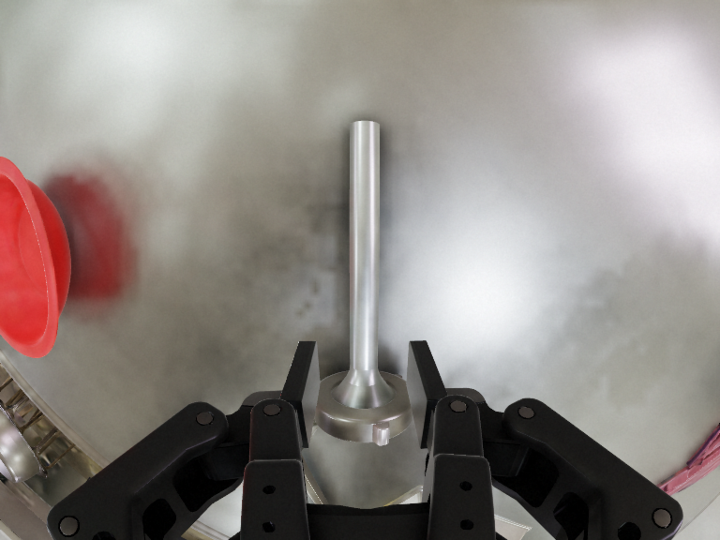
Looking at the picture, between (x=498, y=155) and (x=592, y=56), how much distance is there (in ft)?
0.395

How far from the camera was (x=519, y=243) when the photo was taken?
8.14 inches

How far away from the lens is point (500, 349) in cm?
23.0

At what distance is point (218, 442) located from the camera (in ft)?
0.229

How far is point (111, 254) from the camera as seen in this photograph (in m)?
0.211

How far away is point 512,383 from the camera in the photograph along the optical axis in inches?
9.46

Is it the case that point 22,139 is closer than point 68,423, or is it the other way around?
point 22,139

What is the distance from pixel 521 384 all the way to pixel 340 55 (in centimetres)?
27.9

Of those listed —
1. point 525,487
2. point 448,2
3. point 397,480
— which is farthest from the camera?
point 397,480

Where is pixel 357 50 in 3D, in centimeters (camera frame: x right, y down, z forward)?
(-0.1, -13.6, 17.2)

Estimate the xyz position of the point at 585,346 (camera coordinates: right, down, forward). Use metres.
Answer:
(0.193, 0.065, 0.231)

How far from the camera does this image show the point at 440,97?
18.1cm

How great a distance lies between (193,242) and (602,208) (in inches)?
11.75

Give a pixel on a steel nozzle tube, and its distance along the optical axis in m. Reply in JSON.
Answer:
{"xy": [362, 188], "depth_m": 0.176}

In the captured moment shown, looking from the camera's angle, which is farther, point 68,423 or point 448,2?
point 68,423

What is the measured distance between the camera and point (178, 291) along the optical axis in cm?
21.9

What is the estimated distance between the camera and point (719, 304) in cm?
22.2

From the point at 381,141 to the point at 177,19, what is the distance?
0.578 ft
